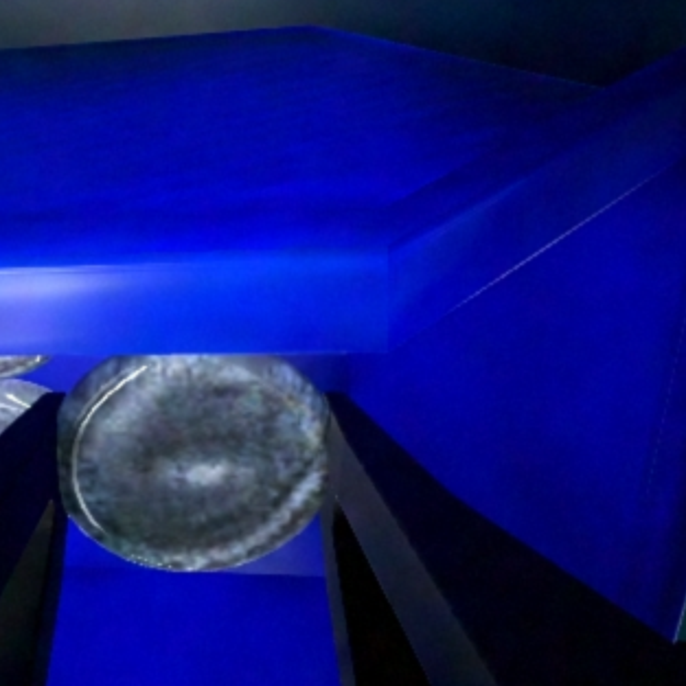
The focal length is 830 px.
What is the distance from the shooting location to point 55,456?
10.2 cm

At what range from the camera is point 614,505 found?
0.310 ft

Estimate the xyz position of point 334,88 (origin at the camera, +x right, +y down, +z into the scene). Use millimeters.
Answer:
(-1, -27, 86)

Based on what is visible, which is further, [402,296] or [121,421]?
[121,421]

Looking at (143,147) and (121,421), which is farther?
(121,421)

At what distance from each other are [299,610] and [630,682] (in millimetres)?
129

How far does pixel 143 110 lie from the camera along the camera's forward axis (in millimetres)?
84

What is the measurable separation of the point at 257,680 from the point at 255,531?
0.230ft

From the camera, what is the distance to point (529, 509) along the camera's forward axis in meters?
0.111

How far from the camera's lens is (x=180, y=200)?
0.062 metres

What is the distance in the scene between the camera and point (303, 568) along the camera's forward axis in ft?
0.609

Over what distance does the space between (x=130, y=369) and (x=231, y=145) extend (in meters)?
0.036

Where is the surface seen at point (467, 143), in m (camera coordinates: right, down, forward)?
(0.010, -0.016, 0.068)

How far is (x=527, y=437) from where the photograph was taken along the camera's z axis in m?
0.105

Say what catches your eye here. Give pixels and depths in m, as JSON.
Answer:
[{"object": "clear lens", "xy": [174, 476], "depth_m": 0.108}]

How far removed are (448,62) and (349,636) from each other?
67 mm

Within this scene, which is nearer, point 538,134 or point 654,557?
point 538,134

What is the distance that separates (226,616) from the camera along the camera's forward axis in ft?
0.590
